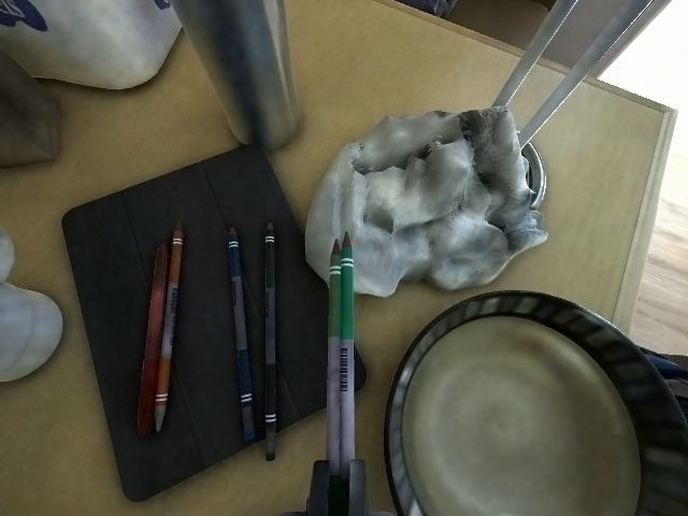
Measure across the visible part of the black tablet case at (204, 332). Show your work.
Actual size ≈ 25.1 cm
Edge pixels: (148, 179), (247, 448)
Size in pixels = √((247 − 148)² + (448 − 179)²) = 287 px
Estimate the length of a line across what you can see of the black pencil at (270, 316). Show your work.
Actual size ≈ 19.0 cm
Edge pixels: (270, 219), (270, 461)
Size in pixels = 461 − 219 = 242 px
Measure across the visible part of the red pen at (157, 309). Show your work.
Actual size ≈ 15.2 cm
Edge pixels: (143, 434), (165, 238)
Size in pixels = √((165 − 143)² + (434 − 238)²) = 197 px
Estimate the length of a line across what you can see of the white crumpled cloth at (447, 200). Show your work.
Actual size ≈ 17.0 cm
Edge pixels: (307, 217), (530, 190)
Size in pixels = √((530 − 307)² + (217 − 190)²) = 225 px
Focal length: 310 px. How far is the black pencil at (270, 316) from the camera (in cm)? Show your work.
Distance = focal length × actual size / size in pixels = 310 × 19.0 / 242 = 24.3 cm
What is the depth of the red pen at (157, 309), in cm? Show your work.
Distance = focal length × actual size / size in pixels = 310 × 15.2 / 197 = 23.9 cm
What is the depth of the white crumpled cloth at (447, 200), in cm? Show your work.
Distance = focal length × actual size / size in pixels = 310 × 17.0 / 225 = 23.4 cm
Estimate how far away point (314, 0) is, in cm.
39.2
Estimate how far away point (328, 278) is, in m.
0.26
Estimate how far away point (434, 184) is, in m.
0.24
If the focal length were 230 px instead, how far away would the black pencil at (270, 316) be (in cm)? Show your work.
Distance = focal length × actual size / size in pixels = 230 × 19.0 / 242 = 18.1 cm
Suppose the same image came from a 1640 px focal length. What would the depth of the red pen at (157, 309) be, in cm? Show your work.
Distance = focal length × actual size / size in pixels = 1640 × 15.2 / 197 = 126.5 cm
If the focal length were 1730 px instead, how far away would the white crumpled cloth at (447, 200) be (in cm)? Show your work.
Distance = focal length × actual size / size in pixels = 1730 × 17.0 / 225 = 130.7 cm
